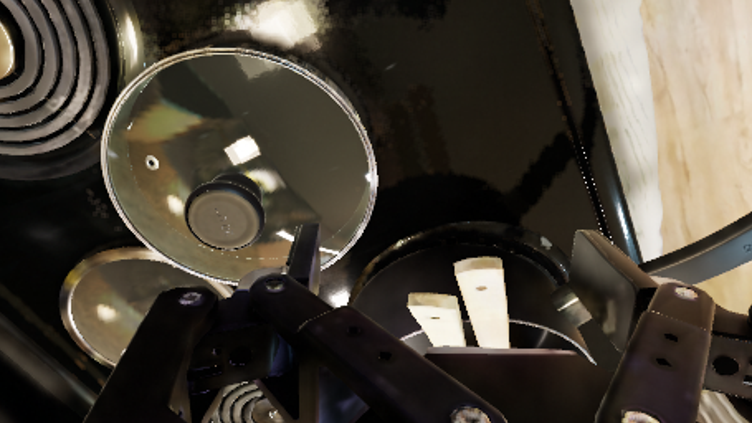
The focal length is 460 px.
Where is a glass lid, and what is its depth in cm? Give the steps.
Position in the image: (265, 166)
Opposite edges: (106, 185), (368, 140)
Span in pixels = √((368 − 106)² + (185 − 140)²) = 266 px
Real span ≈ 20.2 cm
Depth = focal length × real span ÷ span in pixels = 460 × 20.2 ÷ 266 = 34.9 cm
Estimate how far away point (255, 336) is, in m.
0.10
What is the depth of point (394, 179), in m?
0.39
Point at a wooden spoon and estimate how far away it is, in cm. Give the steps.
Position in the image: (442, 329)
Opposite edges: (416, 319), (461, 319)
Span in pixels = 461 − 416 = 45 px
Real span ≈ 2.6 cm
Depth = focal length × real span ÷ span in pixels = 460 × 2.6 ÷ 45 = 26.6 cm
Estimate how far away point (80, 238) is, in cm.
41.3
